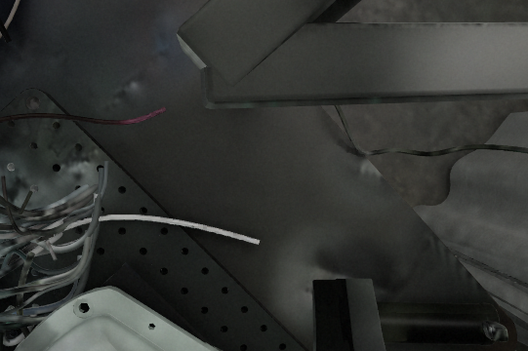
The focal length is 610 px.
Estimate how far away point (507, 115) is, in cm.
159.9
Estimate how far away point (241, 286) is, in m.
0.558
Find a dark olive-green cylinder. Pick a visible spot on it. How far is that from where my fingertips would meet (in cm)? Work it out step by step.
Where the fingertips would meet: pixel (344, 319), depth ≈ 12.5 cm
Dark olive-green cylinder: pixel (404, 315), depth ≈ 56.0 cm
Forward = object depth - fingertip depth = 56.0 - 12.5 = 43.5 cm
Right of the fingertips ≈ 7.7 cm
Down from the fingertips ≈ 7.4 cm
Total distance = sqrt(forward^2 + right^2 + down^2) = sqrt(43.5^2 + 7.7^2 + 7.4^2) = 44.8 cm
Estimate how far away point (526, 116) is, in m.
1.468
